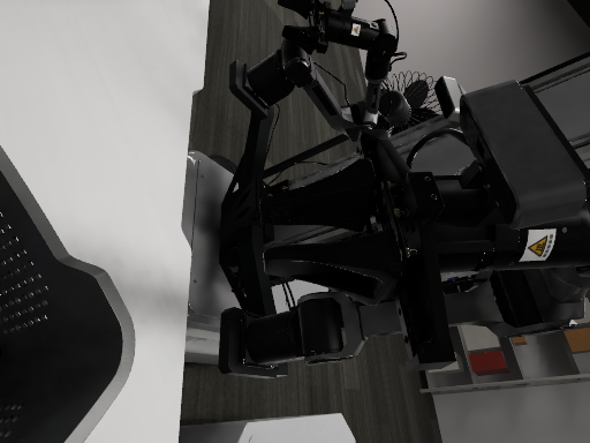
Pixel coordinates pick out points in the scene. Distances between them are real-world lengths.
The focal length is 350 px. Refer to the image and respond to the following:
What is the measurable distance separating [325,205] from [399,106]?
1.33 m

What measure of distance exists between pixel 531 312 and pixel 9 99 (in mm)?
672

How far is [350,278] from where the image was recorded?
21.7 centimetres

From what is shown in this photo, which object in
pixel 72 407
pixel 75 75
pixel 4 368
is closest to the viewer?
pixel 72 407

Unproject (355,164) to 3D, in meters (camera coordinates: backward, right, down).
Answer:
(-0.221, 0.038, -0.036)

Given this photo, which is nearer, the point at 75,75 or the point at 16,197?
the point at 16,197

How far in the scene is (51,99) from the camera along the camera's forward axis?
18.25 inches

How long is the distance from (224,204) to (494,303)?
26.25 inches

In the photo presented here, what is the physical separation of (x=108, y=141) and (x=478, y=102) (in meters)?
0.51

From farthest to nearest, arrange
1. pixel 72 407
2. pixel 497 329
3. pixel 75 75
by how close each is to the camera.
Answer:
1. pixel 75 75
2. pixel 497 329
3. pixel 72 407

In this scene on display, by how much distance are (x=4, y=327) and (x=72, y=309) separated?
95mm

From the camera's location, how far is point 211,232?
88.9cm

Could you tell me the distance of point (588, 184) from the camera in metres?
0.13

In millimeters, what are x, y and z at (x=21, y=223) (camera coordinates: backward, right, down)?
(-247, -192, 1)

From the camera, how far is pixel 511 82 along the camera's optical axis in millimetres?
163

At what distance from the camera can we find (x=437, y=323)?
17.9 cm

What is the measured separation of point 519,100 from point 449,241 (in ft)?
0.25

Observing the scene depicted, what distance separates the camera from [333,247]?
195 mm

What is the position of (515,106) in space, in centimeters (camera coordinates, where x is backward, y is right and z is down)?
(-15.5, 9.7, -5.0)

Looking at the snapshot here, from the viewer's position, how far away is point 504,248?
0.20 metres

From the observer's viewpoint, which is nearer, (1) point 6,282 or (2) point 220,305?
(1) point 6,282

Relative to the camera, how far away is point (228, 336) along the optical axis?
549 mm

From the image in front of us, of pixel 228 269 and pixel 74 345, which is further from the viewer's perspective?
pixel 228 269
